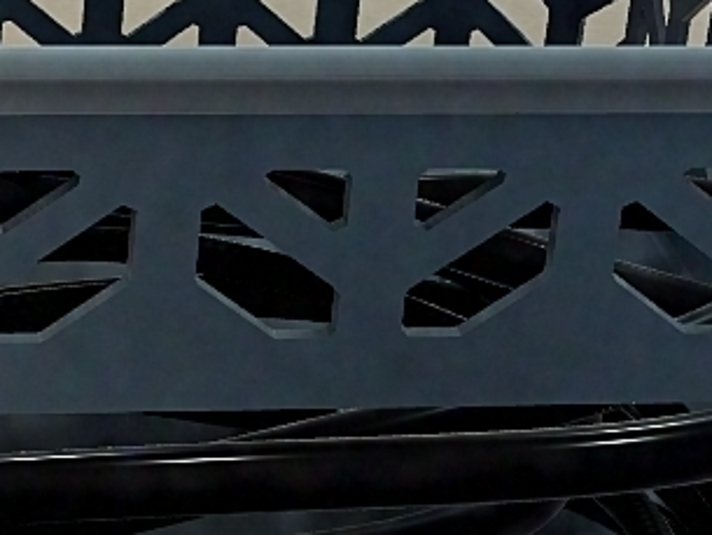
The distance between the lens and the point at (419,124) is 0.432 metres.
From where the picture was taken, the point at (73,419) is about 0.651 metres away.
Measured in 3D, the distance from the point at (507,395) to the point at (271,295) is 0.202 metres.
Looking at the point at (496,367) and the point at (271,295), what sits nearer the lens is the point at (496,367).
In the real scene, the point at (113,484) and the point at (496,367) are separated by 0.060 metres, point to point.
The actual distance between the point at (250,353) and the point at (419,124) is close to 0.024 metres.
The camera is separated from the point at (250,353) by 0.439 metres.
